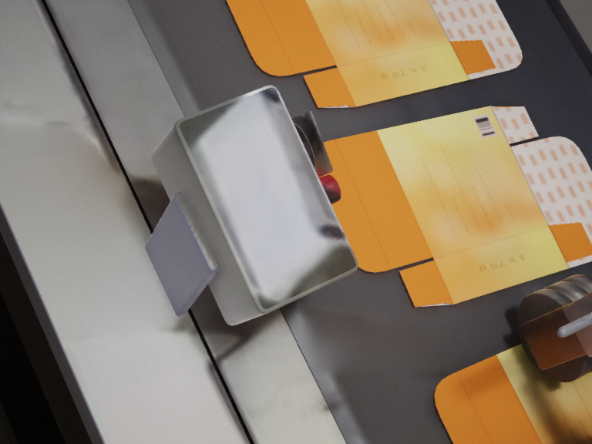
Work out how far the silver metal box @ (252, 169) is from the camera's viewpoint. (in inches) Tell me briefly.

Its depth is about 20.8 inches.

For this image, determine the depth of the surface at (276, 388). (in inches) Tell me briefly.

Maybe 23.7 inches.

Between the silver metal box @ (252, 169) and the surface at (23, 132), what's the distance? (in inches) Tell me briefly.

Close to 6.2 inches.

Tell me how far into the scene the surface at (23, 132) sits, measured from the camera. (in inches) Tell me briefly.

Somewhere near 24.1 inches.

